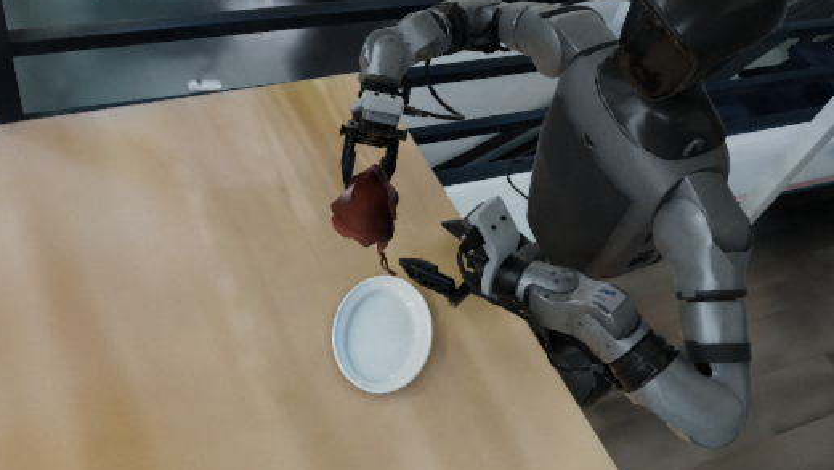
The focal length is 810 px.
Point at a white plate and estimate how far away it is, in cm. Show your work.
Location: (372, 340)
Edges: (331, 334), (433, 334)
Size in pixels = 433 - 331 = 102 px
Real size ≈ 13.1 cm
Distance from the camera = focal length × real size / size in pixels = 810 × 13.1 / 102 = 104.0 cm
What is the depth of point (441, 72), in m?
1.613
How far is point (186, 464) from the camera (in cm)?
89.5
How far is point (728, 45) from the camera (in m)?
0.729
